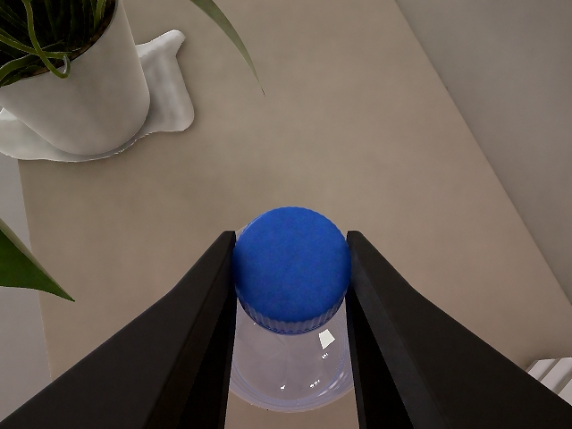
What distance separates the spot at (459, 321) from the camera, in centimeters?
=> About 29.7 centimeters
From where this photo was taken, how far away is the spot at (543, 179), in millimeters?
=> About 290 millimeters
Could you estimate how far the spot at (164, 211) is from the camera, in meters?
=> About 0.326 meters
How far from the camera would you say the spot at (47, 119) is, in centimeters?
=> About 28.0 centimeters
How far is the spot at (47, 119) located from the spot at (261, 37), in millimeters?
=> About 190 millimeters
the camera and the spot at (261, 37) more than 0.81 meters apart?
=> No
